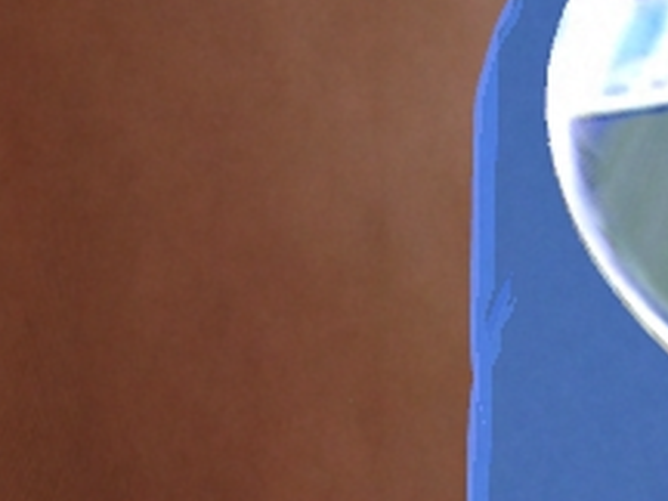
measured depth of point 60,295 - 2.1 meters
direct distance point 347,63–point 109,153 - 0.1 meters
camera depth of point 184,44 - 2.0 meters
